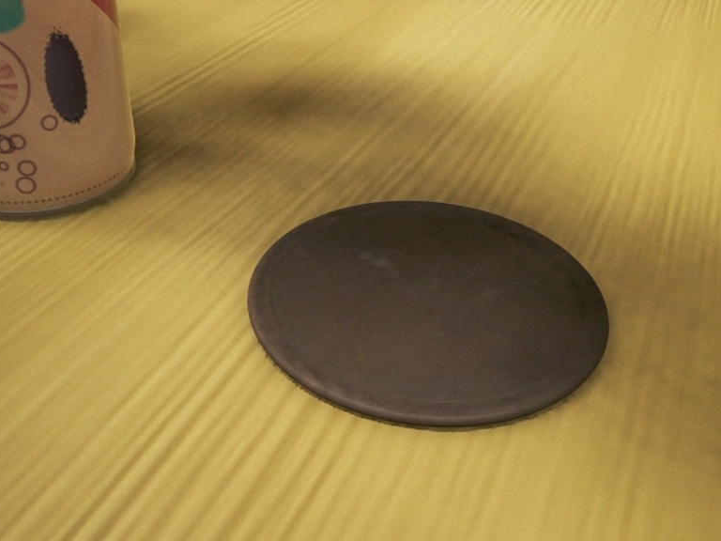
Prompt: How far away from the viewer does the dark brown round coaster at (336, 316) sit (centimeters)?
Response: 21.6 cm

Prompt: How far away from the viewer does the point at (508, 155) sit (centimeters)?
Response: 30.3 cm

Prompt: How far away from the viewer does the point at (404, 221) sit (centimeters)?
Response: 25.7 cm

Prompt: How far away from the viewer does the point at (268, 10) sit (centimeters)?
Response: 43.4 cm

